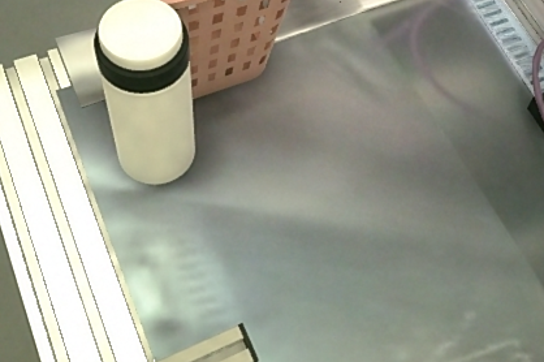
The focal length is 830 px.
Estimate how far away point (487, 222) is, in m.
0.72
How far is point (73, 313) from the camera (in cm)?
63.1
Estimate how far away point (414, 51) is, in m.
0.81
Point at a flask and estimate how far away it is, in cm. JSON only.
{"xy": [152, 110], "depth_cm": 59.9}
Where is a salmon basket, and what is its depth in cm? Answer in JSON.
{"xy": [217, 25], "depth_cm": 65.5}
